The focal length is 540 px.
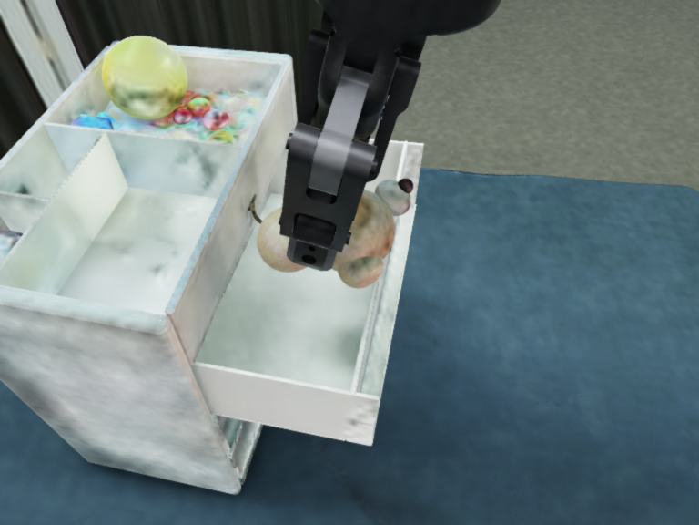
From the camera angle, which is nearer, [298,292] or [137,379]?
[137,379]

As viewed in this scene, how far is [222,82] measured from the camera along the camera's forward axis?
366 mm

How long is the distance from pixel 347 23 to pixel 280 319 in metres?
0.234

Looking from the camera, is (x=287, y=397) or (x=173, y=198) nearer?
(x=287, y=397)

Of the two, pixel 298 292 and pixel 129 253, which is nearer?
pixel 129 253

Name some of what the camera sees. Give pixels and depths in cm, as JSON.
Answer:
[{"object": "small pink ball", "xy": [217, 116], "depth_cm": 33.7}, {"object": "yellow ball", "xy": [137, 80], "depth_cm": 31.1}]

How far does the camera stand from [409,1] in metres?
0.146

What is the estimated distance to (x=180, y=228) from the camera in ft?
1.038

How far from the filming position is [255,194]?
31.4 centimetres

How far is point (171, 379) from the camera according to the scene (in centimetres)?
26.1

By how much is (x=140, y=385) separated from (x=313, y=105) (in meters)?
0.172

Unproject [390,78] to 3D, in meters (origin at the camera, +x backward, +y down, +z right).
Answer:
(-0.165, -0.056, 0.012)

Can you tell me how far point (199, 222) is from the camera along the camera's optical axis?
31.9 cm

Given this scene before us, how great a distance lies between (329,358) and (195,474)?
0.483 feet

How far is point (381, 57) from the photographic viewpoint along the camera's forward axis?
0.523ft

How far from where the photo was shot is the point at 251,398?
289 millimetres

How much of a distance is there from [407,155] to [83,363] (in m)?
0.242

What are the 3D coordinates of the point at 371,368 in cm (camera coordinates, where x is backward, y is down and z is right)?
(-33.7, 6.6, 1.4)
